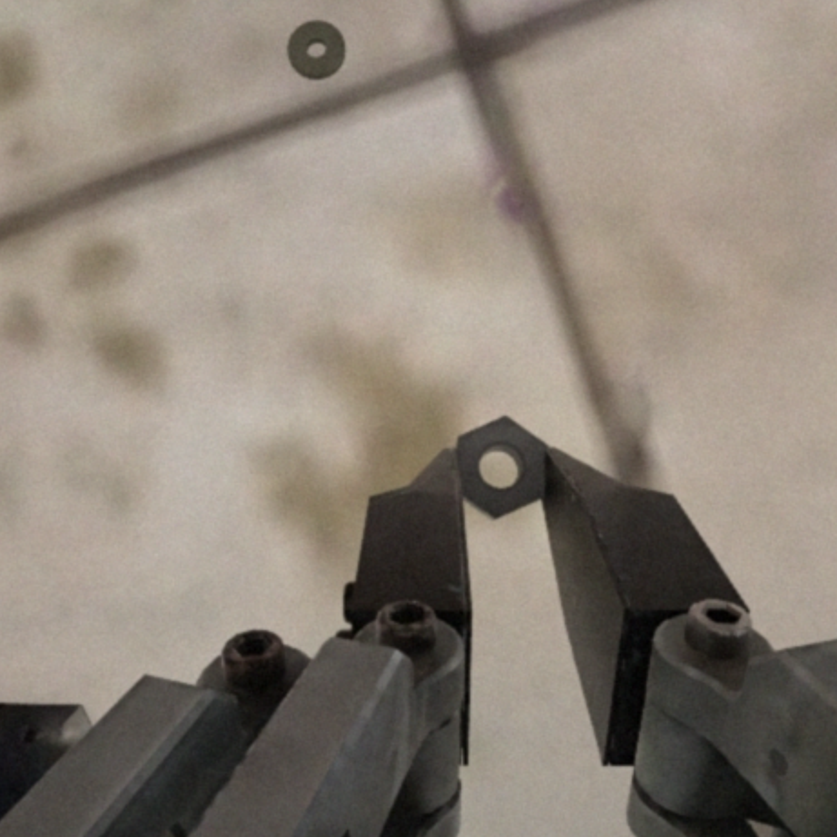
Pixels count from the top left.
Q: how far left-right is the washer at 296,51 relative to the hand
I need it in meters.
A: 0.05 m left
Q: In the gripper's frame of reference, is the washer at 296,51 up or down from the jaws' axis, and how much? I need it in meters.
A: 0.07 m up
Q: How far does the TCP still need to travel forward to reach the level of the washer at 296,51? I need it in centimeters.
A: 12 cm
